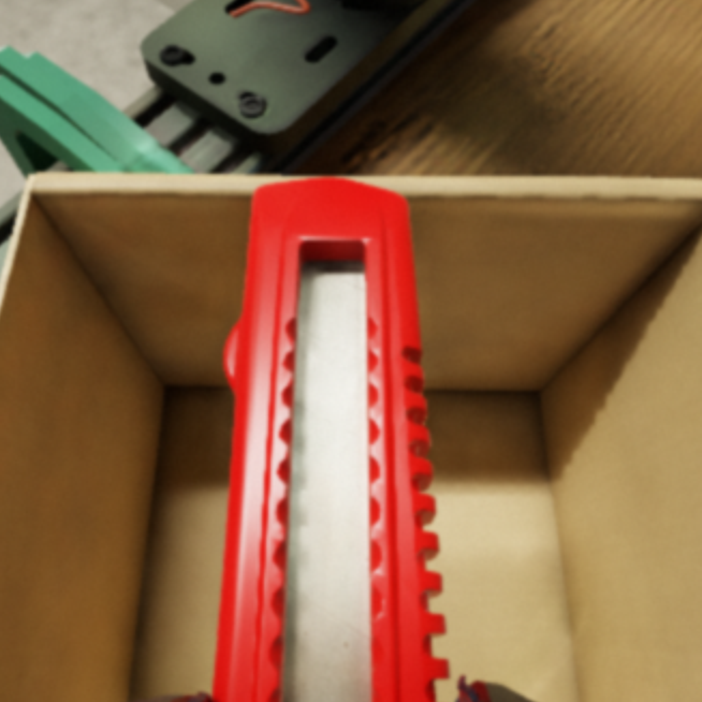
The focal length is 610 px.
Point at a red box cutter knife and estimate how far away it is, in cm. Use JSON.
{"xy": [342, 458], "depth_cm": 7.7}
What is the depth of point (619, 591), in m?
0.155
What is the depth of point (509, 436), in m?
0.203
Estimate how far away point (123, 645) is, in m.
0.169
